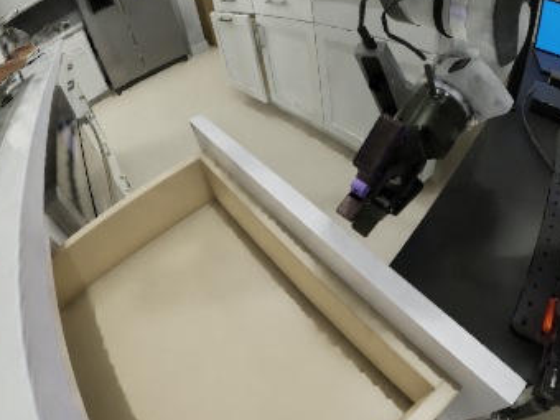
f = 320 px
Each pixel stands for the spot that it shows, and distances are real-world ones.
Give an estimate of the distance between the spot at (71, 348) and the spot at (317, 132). 1692 mm
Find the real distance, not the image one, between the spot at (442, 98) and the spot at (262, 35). 1541 mm
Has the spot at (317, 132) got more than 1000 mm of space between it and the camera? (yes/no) yes
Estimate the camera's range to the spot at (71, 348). 319 mm
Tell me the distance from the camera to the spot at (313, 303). 311 mm
